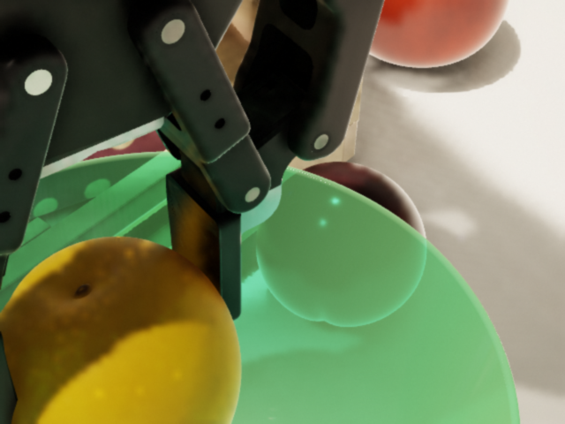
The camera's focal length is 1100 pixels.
Does the camera see the spot at pixel 131,374 from a shorter distance than the spot at pixel 463,57? Return a boolean. Answer: True
Can you measure the spot at pixel 463,57 to the spot at pixel 305,92? Answer: 217 mm
What depth does the camera see the spot at pixel 182,170 at? Answer: 250 mm
Can you tell how far the spot at pixel 234,275 is from the camera? Answer: 256 mm
How far off is the spot at pixel 399,114 from the spot at pixel 131,374? Answer: 238 mm
Is it the spot at pixel 305,92 or the spot at pixel 399,114 that's closer to the camera? Answer: The spot at pixel 305,92
depth from camera for the spot at pixel 545,175 Answer: 415 mm
